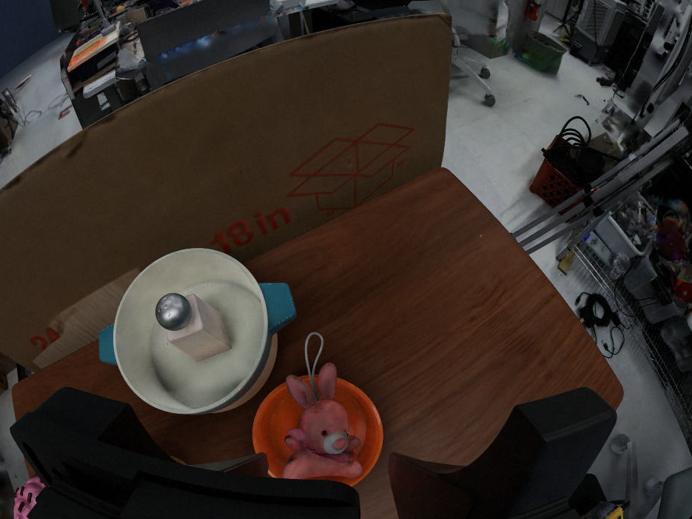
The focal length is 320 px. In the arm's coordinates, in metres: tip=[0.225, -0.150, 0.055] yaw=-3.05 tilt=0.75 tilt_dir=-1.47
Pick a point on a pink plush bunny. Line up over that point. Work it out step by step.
Pink plush bunny: at (328, 456)
Going straight down, the gripper lands at: (330, 450)
Error right in the picture ≈ 0.000 m
Error up in the picture ≈ -0.005 m
Picture right, in the arm's axes = (cos(yaw), sin(yaw)) = (cos(-3.05), sin(-3.05)) = (-0.996, -0.091)
Picture up, in the arm's axes = (-sin(yaw), cos(yaw)) = (0.091, -0.996)
Move = error right × picture right + error up × picture up = 0.000 × (-0.996, -0.091) + (-0.005) × (0.091, -0.996) = (0.000, 0.005) m
Goal = tip + move = (0.225, -0.150) + (0.000, 0.005) = (0.225, -0.145) m
Length of the move = √(0.000² + 0.005²) = 0.005 m
Already lined up (within 0.02 m)? 0.005 < 0.02, so yes
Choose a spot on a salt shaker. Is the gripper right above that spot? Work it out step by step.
Salt shaker: at (183, 327)
Going straight down, the gripper lands at: (330, 450)
Error right in the picture ≈ -0.096 m
Error up in the picture ≈ 0.075 m
Picture right, in the arm's axes = (cos(yaw), sin(yaw)) = (cos(-3.05), sin(-3.05)) = (-0.996, -0.091)
Picture up, in the arm's axes = (-sin(yaw), cos(yaw)) = (0.091, -0.996)
Move = error right × picture right + error up × picture up = -0.096 × (-0.996, -0.091) + 0.075 × (0.091, -0.996) = (0.102, -0.066) m
Goal = tip + move = (0.225, -0.150) + (0.102, -0.066) = (0.327, -0.216) m
Length of the move = √(0.102² + (-0.066)²) = 0.121 m
Lined up (within 0.02 m)? 0.121 ≥ 0.02, so no
